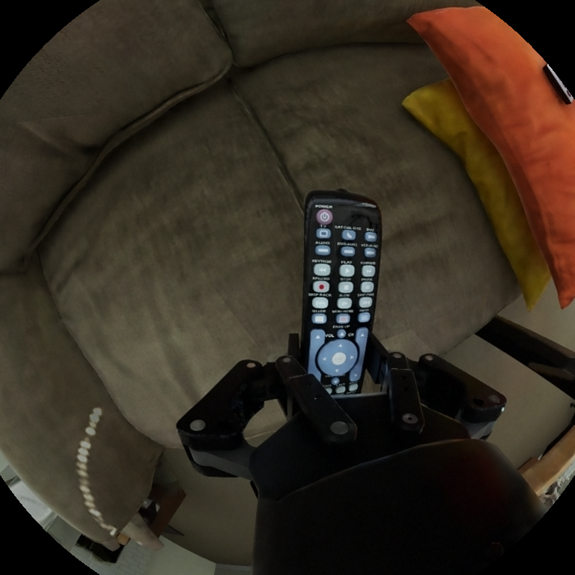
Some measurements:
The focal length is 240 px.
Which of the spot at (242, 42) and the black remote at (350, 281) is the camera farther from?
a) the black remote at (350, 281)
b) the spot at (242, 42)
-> b
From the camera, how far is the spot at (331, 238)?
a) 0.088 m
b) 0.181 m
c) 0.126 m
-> c
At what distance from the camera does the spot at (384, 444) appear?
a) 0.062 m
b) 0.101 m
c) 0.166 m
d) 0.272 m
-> a
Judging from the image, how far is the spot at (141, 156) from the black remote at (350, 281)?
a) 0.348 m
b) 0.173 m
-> a
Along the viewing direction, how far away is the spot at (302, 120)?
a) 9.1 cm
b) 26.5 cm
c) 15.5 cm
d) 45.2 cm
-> b
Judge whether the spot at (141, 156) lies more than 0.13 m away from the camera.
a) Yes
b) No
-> a
